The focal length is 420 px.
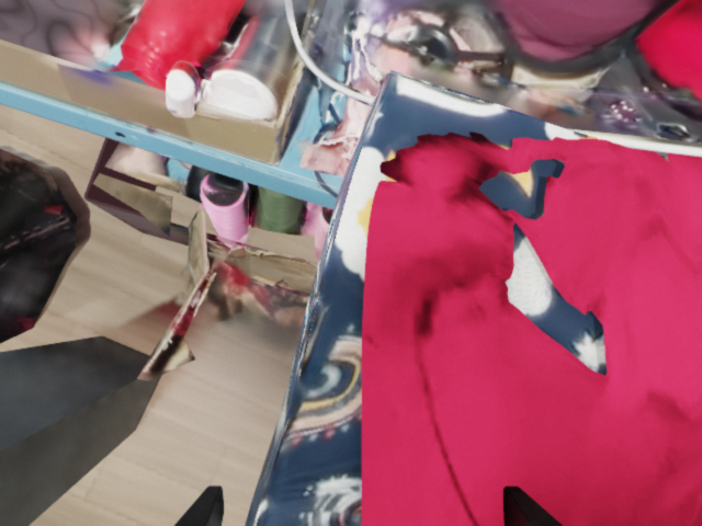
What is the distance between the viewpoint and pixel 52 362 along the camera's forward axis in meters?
0.54

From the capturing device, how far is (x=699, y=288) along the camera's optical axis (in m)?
0.15

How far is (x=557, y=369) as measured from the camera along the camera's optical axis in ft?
0.46

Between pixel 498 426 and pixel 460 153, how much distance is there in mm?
88

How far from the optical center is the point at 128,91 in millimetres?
259

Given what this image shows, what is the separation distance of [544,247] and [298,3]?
0.818 ft

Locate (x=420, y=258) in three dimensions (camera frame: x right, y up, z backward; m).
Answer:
(0.022, 0.002, -0.134)

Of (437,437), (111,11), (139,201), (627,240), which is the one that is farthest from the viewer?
(139,201)

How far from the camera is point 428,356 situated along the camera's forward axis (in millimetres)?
130

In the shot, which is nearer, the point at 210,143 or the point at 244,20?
the point at 244,20

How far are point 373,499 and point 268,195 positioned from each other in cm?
48.6

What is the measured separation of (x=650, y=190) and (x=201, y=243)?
20.30 inches

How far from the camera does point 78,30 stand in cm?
27.1

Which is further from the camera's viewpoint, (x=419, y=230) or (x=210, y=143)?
(x=210, y=143)

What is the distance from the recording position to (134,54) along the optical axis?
0.25m

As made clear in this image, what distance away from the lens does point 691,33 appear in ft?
0.78

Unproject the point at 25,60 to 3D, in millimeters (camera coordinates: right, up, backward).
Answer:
(-204, 127, -252)
